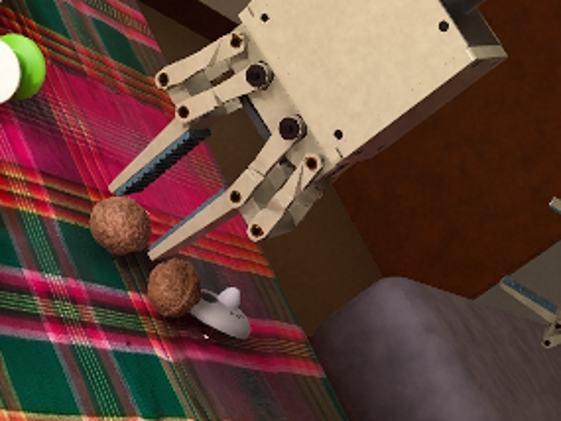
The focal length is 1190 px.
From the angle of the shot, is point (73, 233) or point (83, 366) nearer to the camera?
point (83, 366)

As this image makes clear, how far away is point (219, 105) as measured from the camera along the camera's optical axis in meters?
0.55

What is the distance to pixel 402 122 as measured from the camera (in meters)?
0.51

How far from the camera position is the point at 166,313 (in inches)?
24.78

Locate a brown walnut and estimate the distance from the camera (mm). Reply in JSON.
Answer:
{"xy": [123, 235], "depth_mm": 621}

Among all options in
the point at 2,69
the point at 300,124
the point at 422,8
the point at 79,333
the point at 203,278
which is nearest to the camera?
the point at 422,8

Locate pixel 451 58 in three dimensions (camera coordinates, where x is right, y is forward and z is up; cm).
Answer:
(6.9, 47.8, 6.2)

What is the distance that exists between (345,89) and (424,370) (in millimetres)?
1343

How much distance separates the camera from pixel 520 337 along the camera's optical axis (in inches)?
86.92

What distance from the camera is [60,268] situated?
59.0cm

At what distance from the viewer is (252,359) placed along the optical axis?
697mm

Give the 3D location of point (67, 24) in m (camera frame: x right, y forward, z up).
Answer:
(-0.137, 0.779, 0.120)

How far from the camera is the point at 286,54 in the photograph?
517 millimetres

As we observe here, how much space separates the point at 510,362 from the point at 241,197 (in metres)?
1.58

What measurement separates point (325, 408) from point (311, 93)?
0.28 meters

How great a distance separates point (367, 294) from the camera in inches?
74.36

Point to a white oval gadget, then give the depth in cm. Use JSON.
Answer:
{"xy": [221, 313], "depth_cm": 64.5}

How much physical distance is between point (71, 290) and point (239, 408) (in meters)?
0.12

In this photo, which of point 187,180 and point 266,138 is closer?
point 266,138
